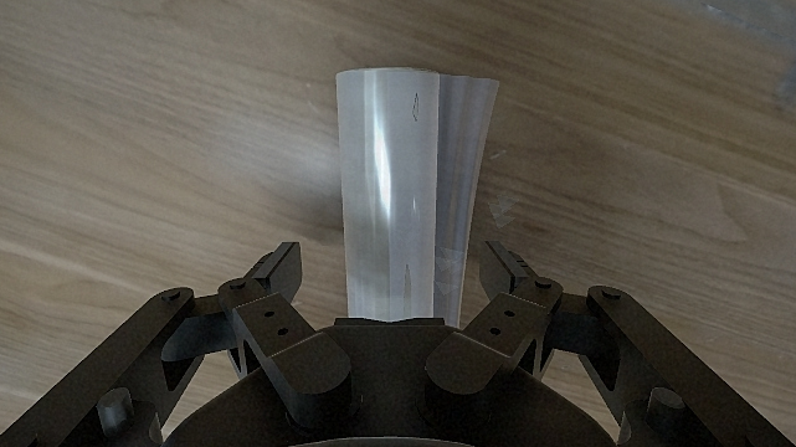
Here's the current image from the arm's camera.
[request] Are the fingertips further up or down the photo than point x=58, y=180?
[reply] Down
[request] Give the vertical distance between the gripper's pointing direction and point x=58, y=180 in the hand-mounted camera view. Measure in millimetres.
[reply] Up 32 millimeters
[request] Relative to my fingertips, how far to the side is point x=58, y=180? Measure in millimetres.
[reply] Left 182 millimeters
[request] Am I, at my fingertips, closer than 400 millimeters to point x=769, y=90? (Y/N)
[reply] Y
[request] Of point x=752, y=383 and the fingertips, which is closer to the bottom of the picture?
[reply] Point x=752, y=383
